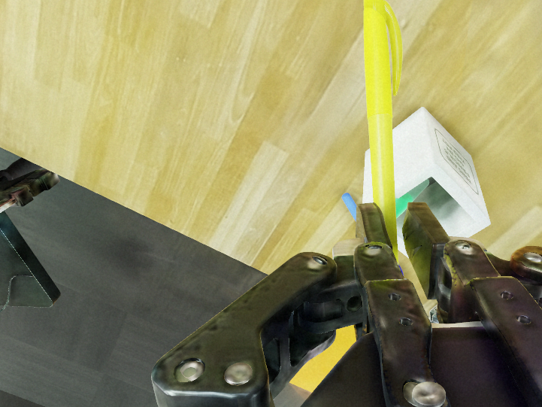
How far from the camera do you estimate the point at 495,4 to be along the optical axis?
28.7 centimetres

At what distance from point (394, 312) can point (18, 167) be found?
2.200ft

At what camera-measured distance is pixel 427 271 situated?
0.137 m

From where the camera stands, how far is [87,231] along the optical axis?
1686mm

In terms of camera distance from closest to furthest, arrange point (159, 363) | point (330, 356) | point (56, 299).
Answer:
point (159, 363) → point (56, 299) → point (330, 356)

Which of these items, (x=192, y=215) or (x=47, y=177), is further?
(x=47, y=177)

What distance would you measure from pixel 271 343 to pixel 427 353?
42mm

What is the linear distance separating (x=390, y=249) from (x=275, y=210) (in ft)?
1.062

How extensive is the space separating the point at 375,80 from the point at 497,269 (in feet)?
0.325

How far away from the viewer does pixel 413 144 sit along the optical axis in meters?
0.311

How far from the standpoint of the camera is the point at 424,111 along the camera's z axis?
0.335 metres

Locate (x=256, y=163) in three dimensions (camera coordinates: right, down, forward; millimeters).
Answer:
(-13, -39, 416)

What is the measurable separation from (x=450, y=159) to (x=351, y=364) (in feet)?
0.835

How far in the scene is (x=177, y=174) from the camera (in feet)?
1.463

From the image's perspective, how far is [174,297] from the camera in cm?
182.2

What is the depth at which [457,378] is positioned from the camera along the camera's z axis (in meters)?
0.081

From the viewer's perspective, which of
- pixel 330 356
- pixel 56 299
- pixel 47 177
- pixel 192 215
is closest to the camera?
pixel 192 215

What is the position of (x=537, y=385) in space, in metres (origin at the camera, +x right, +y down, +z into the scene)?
(0.047, 0.032, 0.070)

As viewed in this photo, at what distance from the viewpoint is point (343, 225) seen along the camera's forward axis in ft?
1.436

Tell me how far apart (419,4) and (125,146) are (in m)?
0.305

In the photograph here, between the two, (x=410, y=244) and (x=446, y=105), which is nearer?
(x=410, y=244)

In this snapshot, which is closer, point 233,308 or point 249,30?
point 233,308

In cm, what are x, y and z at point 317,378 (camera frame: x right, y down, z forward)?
(22.3, 82.1, 196.8)
